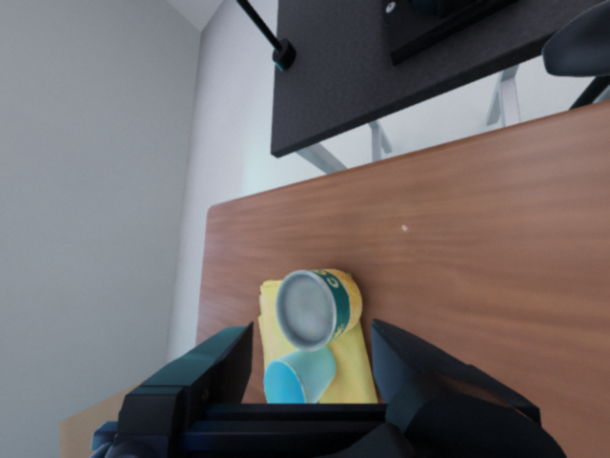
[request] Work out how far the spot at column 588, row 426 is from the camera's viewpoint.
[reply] About 11.1 centimeters
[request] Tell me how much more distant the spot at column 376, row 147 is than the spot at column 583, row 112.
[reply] About 62.0 centimeters
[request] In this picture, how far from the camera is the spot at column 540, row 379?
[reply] About 12.3 centimeters
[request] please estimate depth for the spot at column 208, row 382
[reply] About 4.9 centimeters
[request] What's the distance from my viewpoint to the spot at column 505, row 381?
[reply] About 13.2 centimeters
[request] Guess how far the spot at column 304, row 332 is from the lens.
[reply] About 16.6 centimeters
